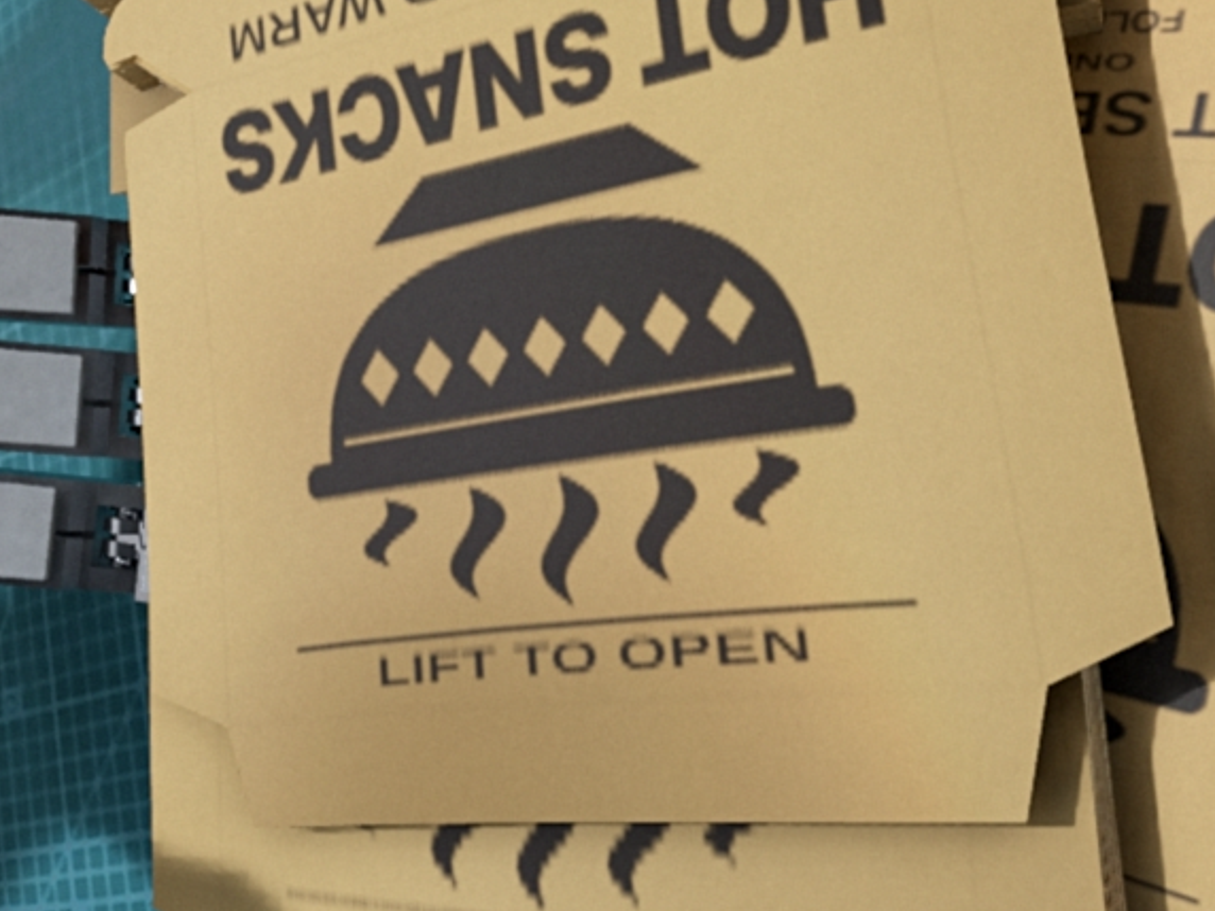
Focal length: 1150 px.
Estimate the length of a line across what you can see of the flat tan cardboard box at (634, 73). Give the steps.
Actual size ≈ 20.0 cm
Endpoints: (142, 122), (1062, 32)
Size in pixels = sqrt((1062 - 142)^2 + (122 - 32)^2) = 924 px
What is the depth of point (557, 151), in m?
0.235
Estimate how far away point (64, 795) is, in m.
0.417
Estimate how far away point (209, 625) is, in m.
0.256
